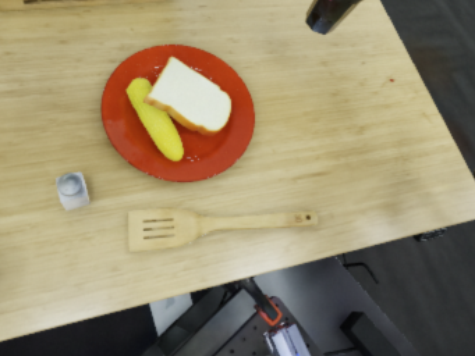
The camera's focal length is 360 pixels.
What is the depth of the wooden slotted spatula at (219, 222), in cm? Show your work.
Actual size ≈ 29.8 cm
Endpoints: (128, 231), (316, 213)
Apparent size = √((316 - 128)² + (231 - 213)²) = 189 px
Depth = focal length · actual size / apparent size = 360 · 29.8 / 189 = 56.8 cm
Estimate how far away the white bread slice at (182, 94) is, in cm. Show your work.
Actual size ≈ 13.3 cm
Endpoints: (157, 78), (226, 122)
Apparent size = √((226 - 157)² + (122 - 78)²) = 82 px
Depth = focal length · actual size / apparent size = 360 · 13.3 / 82 = 58.4 cm
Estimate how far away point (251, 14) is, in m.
0.741
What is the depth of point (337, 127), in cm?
66.7
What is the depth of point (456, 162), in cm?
68.7
